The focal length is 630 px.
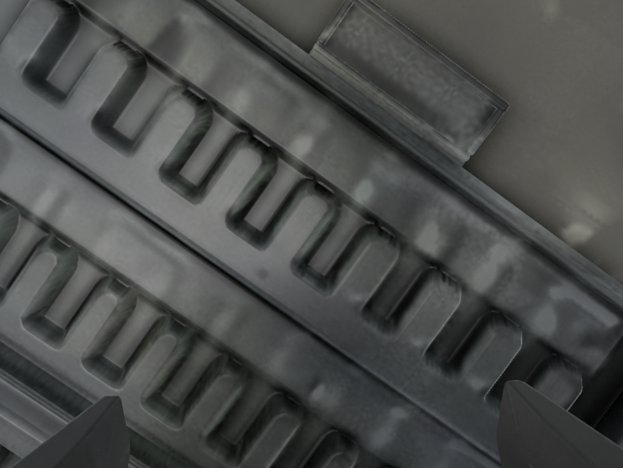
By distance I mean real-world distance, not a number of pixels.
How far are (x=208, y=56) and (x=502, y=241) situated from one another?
0.098 m

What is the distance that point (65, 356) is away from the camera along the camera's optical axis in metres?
0.174

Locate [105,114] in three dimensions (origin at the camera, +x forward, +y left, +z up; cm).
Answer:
(17.1, 5.7, 3.3)

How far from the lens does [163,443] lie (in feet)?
0.582

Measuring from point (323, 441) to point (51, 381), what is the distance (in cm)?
7.9

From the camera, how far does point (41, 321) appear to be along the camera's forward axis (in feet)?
0.585

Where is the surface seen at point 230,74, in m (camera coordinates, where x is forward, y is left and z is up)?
(0.174, 0.022, 0.044)

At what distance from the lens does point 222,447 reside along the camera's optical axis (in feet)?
0.596

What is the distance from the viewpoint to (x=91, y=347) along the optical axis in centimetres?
17.5

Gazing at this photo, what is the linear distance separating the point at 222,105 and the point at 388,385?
9.3 centimetres

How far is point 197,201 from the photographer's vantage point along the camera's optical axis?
172mm

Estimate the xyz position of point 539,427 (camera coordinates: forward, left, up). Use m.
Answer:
(0.094, -0.034, -0.029)

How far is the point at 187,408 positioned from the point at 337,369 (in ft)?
0.146

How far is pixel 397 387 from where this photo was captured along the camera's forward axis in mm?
178

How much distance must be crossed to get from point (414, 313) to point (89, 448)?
0.339ft

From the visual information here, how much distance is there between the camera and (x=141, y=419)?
0.579ft

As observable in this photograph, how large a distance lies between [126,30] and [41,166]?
45mm

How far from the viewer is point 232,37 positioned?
173 millimetres
